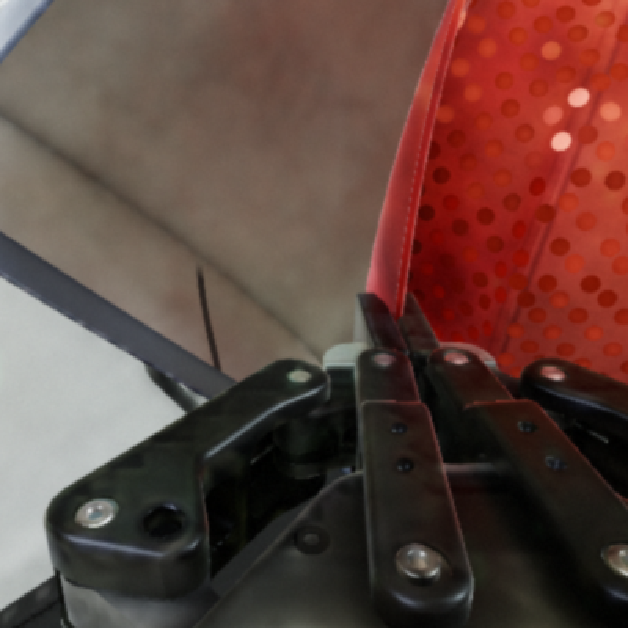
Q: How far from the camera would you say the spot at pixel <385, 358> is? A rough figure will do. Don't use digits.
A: Thirteen centimetres.
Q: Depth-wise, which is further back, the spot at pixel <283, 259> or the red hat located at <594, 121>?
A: The spot at pixel <283, 259>.
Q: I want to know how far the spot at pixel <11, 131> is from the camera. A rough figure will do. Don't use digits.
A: Twenty-five centimetres.
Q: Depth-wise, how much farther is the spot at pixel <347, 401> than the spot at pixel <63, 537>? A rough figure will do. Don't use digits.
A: Four centimetres.
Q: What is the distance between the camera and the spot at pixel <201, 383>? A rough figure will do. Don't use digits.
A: Twenty-four centimetres.
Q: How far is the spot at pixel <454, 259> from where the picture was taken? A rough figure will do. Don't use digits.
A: Seventeen centimetres.
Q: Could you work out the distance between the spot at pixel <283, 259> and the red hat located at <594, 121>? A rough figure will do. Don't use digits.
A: Twenty-three centimetres.
